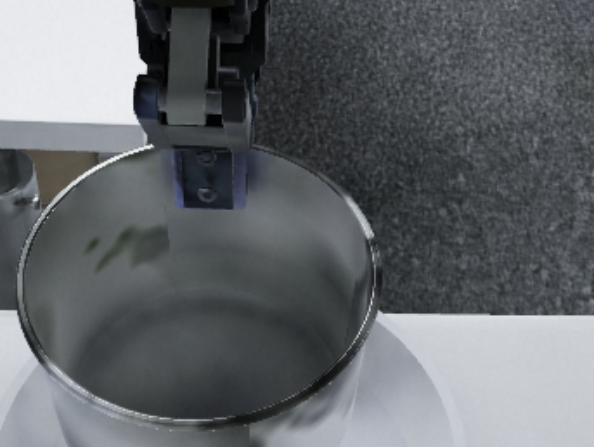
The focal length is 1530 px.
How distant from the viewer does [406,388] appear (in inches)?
21.56

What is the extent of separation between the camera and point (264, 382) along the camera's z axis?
49.5 cm

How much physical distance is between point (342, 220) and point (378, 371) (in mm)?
111

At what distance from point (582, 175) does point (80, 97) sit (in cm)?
106.0

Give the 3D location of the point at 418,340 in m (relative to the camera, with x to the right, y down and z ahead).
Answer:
(0.048, 0.046, 0.606)

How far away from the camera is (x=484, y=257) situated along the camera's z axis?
69.65 inches

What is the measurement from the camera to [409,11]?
2032 millimetres

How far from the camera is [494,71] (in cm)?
196.1

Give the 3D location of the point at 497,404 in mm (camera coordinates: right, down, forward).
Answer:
(77, 70, 587)

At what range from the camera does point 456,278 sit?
1.75 meters

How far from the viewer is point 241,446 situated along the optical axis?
1.384 feet

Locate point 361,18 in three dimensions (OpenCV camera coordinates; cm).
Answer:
(8.4, -27.1, 202.2)

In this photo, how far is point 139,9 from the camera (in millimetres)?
410

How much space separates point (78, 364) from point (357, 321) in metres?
0.09

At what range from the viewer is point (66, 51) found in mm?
925
